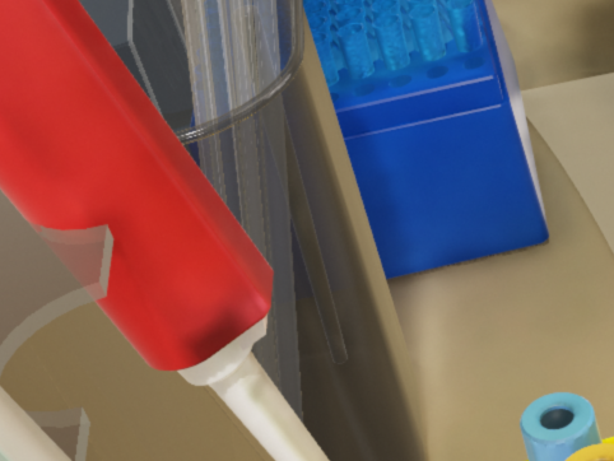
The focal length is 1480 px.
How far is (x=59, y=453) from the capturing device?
0.561 ft

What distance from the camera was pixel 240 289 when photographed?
0.26 m

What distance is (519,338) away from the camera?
1.492 feet

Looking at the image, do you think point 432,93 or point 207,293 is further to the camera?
point 432,93

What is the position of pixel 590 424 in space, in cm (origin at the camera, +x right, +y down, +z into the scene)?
(5.6, 3.8, 29.1)

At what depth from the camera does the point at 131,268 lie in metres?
0.25

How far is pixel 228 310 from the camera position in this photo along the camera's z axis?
10.25 inches

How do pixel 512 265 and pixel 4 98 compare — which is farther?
pixel 512 265

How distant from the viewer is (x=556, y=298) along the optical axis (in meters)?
0.47

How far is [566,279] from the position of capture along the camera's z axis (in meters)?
0.47

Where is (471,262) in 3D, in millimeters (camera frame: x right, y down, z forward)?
(55, 11, 494)

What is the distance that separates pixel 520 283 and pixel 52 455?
0.32m

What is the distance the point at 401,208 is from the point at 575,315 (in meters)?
0.07

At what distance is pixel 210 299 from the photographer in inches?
10.17

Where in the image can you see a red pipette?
(41, 110)

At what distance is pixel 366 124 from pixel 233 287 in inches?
8.52

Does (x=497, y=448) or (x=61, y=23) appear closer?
(x=61, y=23)
